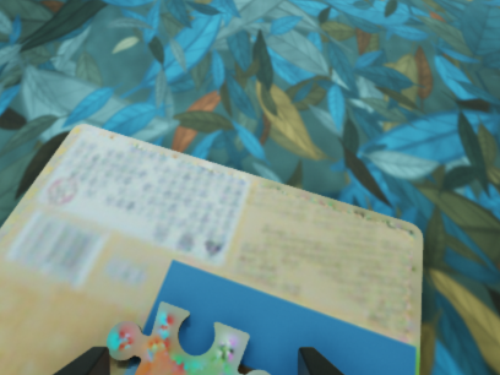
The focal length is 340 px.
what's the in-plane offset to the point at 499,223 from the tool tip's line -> The gripper is lined up with the point at 499,223 once it moves 0.113 m right and 0.026 m up.
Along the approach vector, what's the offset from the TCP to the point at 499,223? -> For the fingertips to be even with the point at 499,223, the arm must advance 0.043 m.
